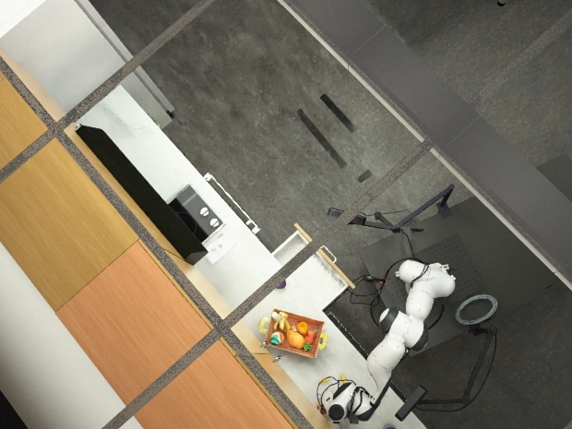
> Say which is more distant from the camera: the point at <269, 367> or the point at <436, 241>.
The point at <436, 241>.
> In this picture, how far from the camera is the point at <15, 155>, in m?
2.18 m.
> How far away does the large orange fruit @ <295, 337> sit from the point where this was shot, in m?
3.11 m.
